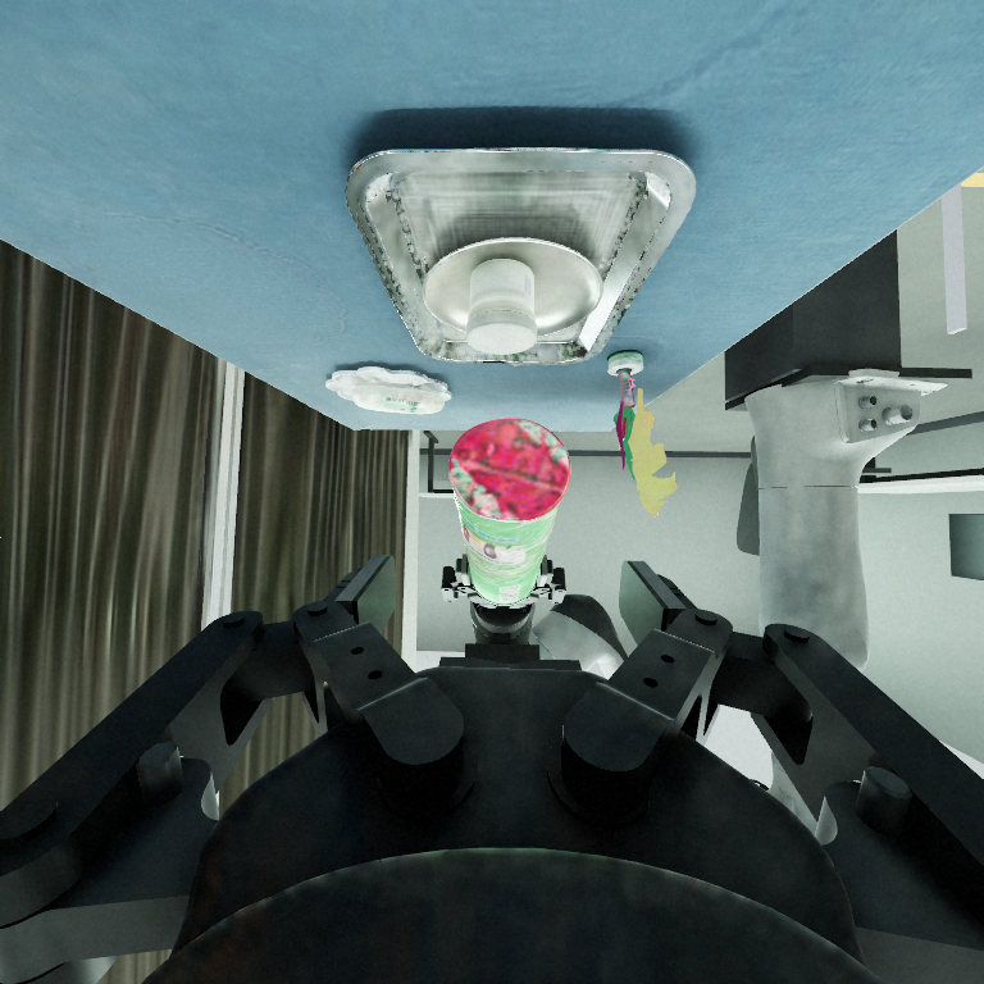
Question: Determine the axial distance between the fingertips and the small metal plate @ x=557, y=292. Use mm. Use a full sentence.
Answer: Along where the gripper points, the separation between its tips and the small metal plate @ x=557, y=292 is 202 mm.

Question: Looking at the gripper, is the small metal plate @ x=557, y=292 off to its left or its right? Use a full sentence.
Answer: Relative to my fingers, the small metal plate @ x=557, y=292 is on my right.

Question: Is the gap between the fingertips and the green chip can smaller than 100 mm?
Answer: yes

Question: Along the approach direction, how far is the colorful toy past the fingertips (mm)? Use a full sentence.
Answer: The approach-axis offset between the TCP and the colorful toy is 295 mm.

Question: Say whether the small white tub @ x=492, y=281 is less than 100 mm from the pincer tips.
Answer: no

Question: Is the target, the colorful toy, left or right of where the fingers are? Use a full sentence.
Answer: To reach the colorful toy, the hand has to go right.

Question: How far is point x=545, y=639 displaced vertically from the end effector's aim, in the end effector frame (mm)? Use a full sentence.
Answer: For the arm to point straight at point x=545, y=639, its up/down shift in the gripper's own frame is 258 mm down.

